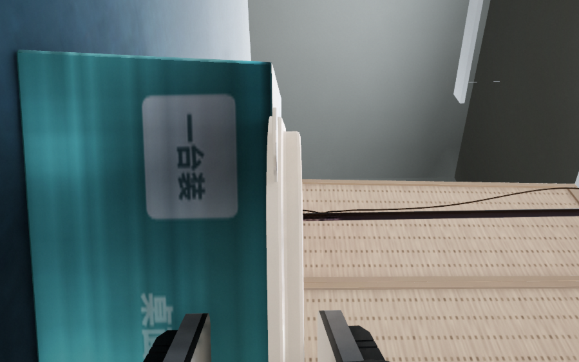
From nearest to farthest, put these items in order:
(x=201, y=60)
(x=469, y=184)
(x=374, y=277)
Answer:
(x=201, y=60) → (x=374, y=277) → (x=469, y=184)

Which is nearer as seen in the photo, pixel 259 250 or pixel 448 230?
pixel 259 250

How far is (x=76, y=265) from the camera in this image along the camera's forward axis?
0.561ft

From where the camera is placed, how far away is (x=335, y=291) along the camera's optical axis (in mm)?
1346

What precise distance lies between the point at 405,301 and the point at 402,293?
29 mm

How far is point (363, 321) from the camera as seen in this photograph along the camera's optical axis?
1.265 m

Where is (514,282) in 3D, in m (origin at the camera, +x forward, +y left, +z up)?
(1.357, -0.586, -0.264)

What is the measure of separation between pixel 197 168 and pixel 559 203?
5.652 feet

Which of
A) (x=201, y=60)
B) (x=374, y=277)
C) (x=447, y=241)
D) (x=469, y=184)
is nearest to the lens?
(x=201, y=60)

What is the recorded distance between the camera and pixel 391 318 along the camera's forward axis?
4.171 feet

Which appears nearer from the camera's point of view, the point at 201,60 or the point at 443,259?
the point at 201,60

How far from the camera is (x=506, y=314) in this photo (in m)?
1.279

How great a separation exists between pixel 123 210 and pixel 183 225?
20mm

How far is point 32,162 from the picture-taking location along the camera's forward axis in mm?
167

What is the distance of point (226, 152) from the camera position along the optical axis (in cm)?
16.7

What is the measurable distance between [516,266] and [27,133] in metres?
1.455

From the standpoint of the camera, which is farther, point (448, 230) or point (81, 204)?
point (448, 230)

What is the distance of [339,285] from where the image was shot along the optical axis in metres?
1.354

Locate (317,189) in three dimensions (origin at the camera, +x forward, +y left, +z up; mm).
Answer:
(1702, -93, -26)

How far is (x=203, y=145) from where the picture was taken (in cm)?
16.7

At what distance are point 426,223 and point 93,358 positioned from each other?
4.831 feet

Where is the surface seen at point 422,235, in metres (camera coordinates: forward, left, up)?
(1.521, -0.390, -0.159)

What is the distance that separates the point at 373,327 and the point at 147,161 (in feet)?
3.828
